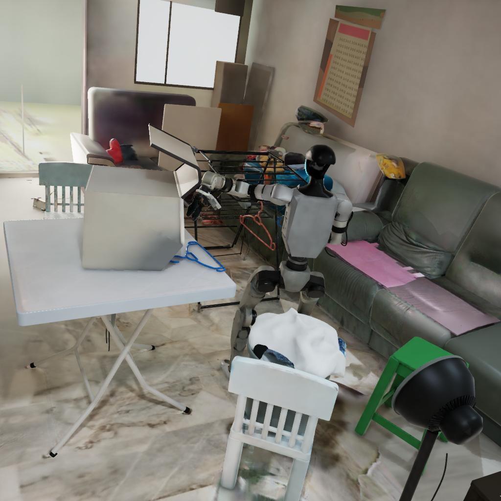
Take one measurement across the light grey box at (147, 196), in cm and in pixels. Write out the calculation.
True size ≈ 34.7 cm
Opposite edges: (84, 194), (183, 198)
Size in pixels = √((183 - 84)² + (198 - 194)²) = 99 px
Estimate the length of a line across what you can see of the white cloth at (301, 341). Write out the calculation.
True size ≈ 36.0 cm
Opposite edges: (255, 321), (345, 361)
Size in pixels = √((345 - 255)² + (361 - 321)²) = 98 px
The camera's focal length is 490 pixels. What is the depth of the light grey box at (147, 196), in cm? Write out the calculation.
Depth = focal length · true size / size in pixels = 490 · 34.7 / 99 = 171.7 cm
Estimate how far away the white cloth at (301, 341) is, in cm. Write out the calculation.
Depth = focal length · true size / size in pixels = 490 · 36.0 / 98 = 180.0 cm
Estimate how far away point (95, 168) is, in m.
1.96
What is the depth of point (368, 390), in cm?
258.9
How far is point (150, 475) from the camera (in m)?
1.91
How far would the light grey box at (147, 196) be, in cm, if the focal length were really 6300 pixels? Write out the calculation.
Depth = focal length · true size / size in pixels = 6300 · 34.7 / 99 = 2208.2 cm
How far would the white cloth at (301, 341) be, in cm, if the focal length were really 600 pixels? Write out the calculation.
Depth = focal length · true size / size in pixels = 600 · 36.0 / 98 = 220.4 cm
